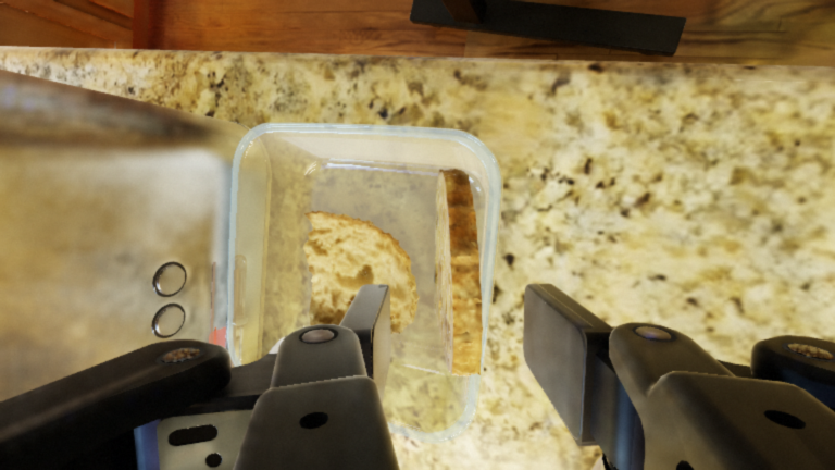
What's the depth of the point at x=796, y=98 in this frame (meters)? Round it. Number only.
0.19
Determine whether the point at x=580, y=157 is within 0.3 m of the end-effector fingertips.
yes
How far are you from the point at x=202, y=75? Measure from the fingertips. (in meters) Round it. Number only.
0.32
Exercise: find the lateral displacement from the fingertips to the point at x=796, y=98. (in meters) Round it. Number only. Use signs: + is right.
0.17
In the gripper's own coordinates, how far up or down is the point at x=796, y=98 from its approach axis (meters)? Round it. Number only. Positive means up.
0.08
